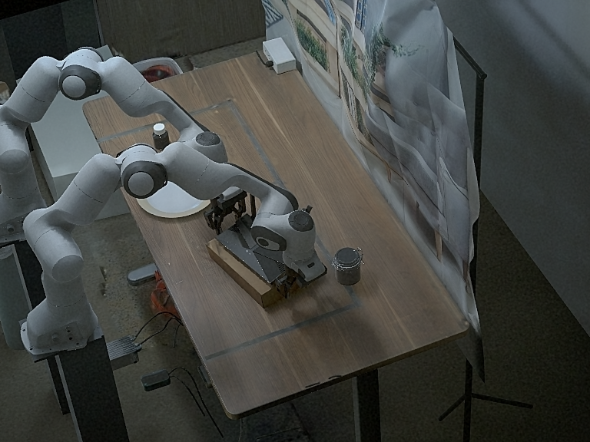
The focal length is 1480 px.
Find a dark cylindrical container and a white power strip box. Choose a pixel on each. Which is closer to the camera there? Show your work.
Dark cylindrical container: pixel (346, 268), depth: about 427.5 cm
White power strip box: pixel (270, 51), depth: about 508.3 cm
Comparison: 427.5 < 508.3
Closer: dark cylindrical container
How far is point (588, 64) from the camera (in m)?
4.596
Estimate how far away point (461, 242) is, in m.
4.069
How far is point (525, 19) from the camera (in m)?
4.937
